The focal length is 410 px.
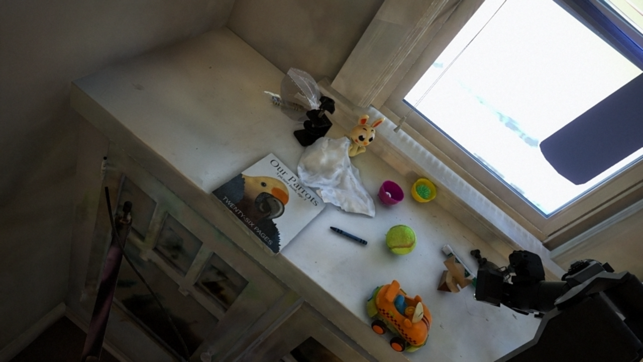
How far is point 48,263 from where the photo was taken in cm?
113.0

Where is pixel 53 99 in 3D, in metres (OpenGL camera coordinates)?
(-0.483, 0.147, -0.732)

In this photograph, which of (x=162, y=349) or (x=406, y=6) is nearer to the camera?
(x=406, y=6)

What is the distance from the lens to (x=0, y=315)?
3.585ft

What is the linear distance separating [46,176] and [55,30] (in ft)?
1.178

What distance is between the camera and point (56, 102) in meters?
0.742

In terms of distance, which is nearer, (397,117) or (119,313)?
(397,117)

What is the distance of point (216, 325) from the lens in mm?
1001

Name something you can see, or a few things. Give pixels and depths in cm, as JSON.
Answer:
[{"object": "clear plastic bag", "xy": [302, 99], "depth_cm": 90.5}, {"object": "book", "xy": [254, 205], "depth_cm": 74.6}, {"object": "black clamp", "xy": [313, 132], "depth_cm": 92.0}, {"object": "crumpled white sheet", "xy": [333, 182], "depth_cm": 88.6}, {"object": "magenta cup", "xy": [396, 195], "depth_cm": 96.3}]

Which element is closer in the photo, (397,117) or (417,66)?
(417,66)

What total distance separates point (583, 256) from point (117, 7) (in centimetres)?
112.1

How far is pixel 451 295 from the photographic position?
2.846 feet

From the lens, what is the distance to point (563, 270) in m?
1.003

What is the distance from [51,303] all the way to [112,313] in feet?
0.768

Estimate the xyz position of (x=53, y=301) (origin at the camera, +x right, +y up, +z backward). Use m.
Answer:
(-0.881, -0.397, -1.336)

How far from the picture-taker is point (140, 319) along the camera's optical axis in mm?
1227

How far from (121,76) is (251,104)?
27.1cm

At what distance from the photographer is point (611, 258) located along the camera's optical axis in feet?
3.067
